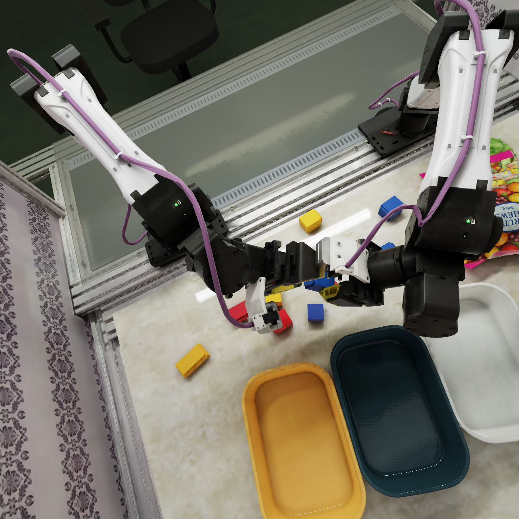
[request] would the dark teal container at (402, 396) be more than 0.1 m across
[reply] Yes.
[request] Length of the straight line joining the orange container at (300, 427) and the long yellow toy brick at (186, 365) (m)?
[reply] 0.25 m
